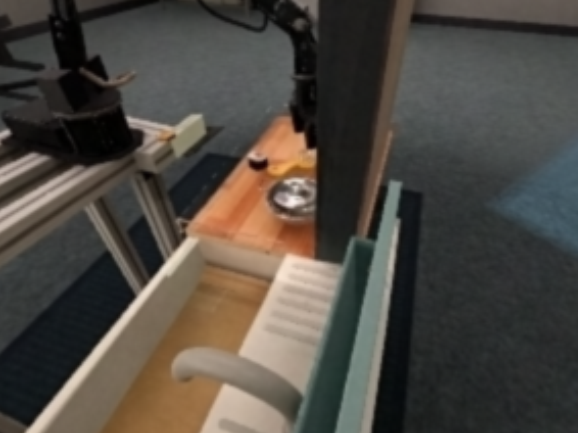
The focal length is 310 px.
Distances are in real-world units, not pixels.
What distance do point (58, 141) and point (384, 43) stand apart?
0.526 m

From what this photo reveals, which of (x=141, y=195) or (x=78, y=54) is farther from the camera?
(x=141, y=195)

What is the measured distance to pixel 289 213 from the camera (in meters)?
0.439

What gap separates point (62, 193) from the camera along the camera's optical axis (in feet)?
1.541

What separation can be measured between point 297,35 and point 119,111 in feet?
1.008

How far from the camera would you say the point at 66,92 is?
45.2cm

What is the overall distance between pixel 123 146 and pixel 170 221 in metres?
0.218

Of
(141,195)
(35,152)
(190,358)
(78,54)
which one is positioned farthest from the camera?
(141,195)

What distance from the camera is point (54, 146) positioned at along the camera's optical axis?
54.5 cm

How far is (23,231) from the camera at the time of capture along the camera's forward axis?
0.438 m

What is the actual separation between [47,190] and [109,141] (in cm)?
10.8

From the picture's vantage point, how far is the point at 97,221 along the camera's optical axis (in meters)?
0.809

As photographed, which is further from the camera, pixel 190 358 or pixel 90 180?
pixel 90 180

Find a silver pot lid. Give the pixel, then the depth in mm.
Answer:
(282, 197), 454 mm

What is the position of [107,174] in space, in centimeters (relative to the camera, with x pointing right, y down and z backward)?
(-28.0, -6.6, -52.6)

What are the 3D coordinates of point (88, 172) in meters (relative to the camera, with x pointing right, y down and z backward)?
(-0.296, -0.066, -0.506)

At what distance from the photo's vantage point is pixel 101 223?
0.807 m

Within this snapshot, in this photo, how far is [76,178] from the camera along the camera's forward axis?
1.623ft
